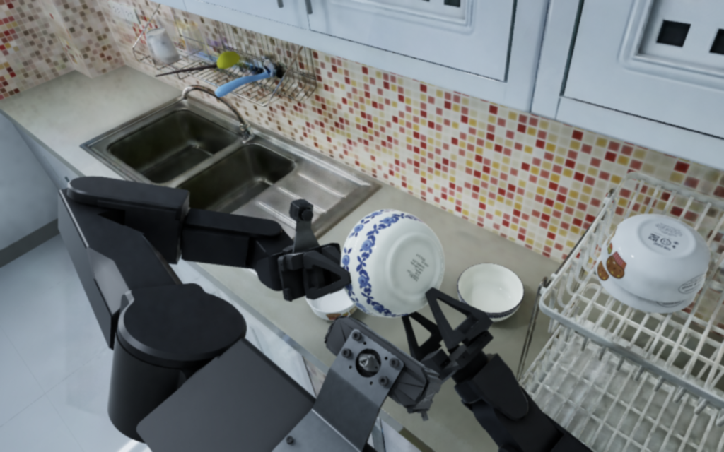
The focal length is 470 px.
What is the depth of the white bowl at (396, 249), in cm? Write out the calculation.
True size ≈ 14.4 cm
Opposite edges: (387, 316), (398, 210)
Size in pixels = sqrt((398 - 387)^2 + (316 - 210)^2) = 107 px
Distance = focal length * true size / size in pixels = 470 * 14.4 / 107 = 63.3 cm
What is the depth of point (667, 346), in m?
1.04
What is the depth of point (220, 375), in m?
0.41
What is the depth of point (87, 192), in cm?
67.7
